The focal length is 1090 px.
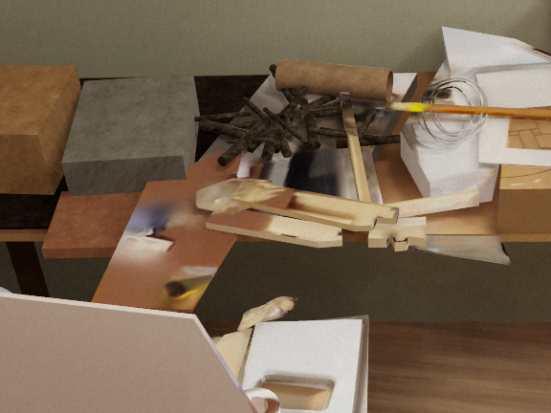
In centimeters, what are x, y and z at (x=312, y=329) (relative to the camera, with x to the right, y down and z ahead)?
(6.4, 21.3, 188.7)

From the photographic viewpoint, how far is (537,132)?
2015mm

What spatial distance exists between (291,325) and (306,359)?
0.089 metres

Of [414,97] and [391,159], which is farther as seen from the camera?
[414,97]

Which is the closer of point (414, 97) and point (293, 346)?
point (293, 346)

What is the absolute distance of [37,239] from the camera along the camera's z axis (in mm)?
2083

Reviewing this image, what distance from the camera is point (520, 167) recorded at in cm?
193.5

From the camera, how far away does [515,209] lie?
6.295 ft

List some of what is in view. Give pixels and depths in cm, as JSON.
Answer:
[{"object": "wooden dowel stick", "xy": [457, 109], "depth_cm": 206.8}, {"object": "small cardboard box", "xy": [530, 200], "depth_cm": 190.2}, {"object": "cardboard tube", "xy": [338, 76], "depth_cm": 223.7}]

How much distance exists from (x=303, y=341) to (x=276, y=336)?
5.0 centimetres

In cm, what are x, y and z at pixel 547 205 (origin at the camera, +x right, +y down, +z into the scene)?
(47.8, -0.3, 190.5)

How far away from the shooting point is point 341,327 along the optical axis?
6.178 feet

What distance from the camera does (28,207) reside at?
2132 mm

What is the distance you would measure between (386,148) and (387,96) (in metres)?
0.132

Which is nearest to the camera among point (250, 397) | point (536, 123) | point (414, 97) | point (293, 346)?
point (250, 397)

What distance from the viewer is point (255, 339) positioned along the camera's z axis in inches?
74.05

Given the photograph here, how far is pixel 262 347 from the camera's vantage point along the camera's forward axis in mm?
1865

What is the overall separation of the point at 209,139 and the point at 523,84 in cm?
64.5
